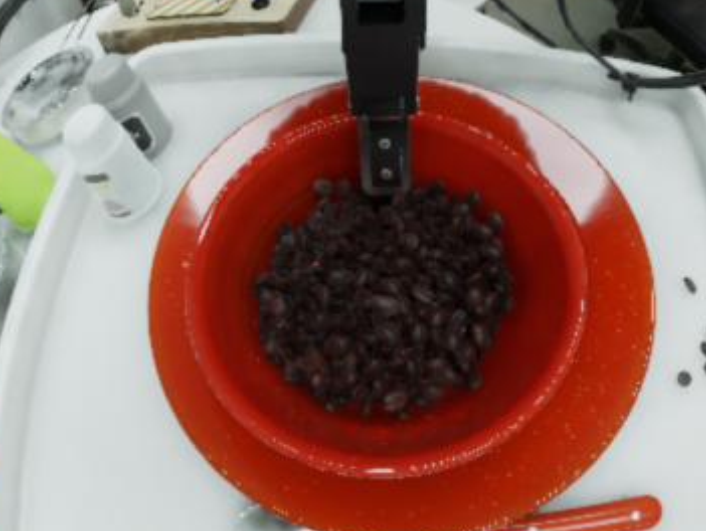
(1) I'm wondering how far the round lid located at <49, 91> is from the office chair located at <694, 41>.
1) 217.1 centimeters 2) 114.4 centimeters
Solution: 2)
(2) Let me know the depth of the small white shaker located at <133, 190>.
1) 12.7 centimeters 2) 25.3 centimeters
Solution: 2)
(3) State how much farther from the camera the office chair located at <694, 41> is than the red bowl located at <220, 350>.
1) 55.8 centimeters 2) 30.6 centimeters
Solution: 1)
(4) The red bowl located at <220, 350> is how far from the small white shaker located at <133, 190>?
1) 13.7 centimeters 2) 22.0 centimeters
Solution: 1)
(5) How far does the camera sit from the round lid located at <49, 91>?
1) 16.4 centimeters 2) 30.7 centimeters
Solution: 2)
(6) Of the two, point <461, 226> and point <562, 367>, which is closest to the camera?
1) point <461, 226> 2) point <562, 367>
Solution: 2)
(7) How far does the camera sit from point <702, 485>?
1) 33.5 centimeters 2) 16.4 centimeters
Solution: 2)
